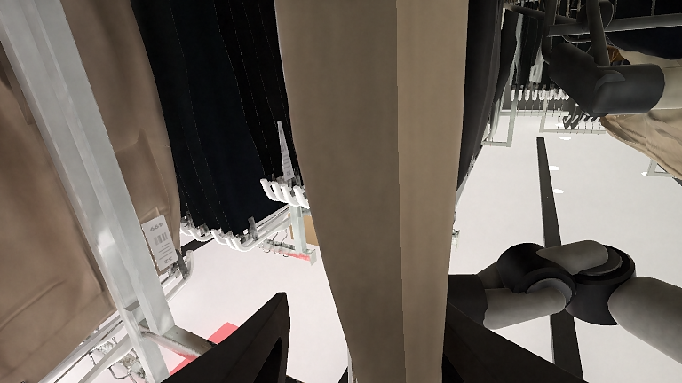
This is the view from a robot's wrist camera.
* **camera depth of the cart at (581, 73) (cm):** 23.1
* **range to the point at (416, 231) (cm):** 3.7
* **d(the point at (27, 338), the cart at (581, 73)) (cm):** 63.1
